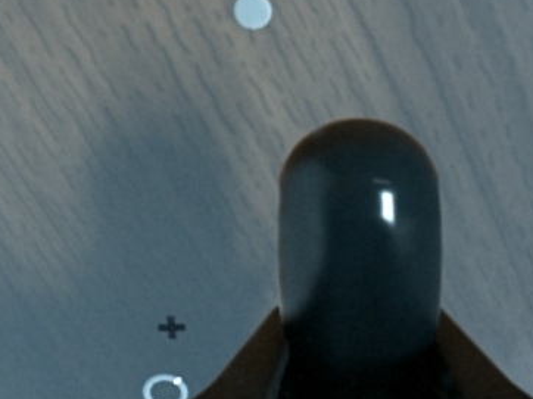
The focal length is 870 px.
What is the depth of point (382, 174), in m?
0.107
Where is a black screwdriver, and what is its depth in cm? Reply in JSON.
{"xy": [327, 245], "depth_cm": 10.7}
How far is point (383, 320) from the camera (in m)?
0.112
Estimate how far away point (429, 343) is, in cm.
11.9
